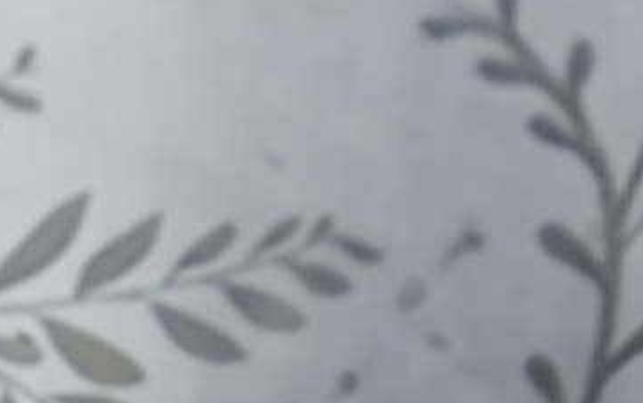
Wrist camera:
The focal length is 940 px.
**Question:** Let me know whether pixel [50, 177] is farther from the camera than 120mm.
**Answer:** No.

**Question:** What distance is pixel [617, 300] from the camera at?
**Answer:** 90mm.

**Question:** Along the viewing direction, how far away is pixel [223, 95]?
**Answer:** 89mm.

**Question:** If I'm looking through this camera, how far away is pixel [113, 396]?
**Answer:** 97mm.

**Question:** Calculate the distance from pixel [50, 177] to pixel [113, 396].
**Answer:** 23mm.

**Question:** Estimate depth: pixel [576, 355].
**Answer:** 91mm.

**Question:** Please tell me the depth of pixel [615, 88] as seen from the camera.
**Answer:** 86mm.

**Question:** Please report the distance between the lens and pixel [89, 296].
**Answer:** 95mm.

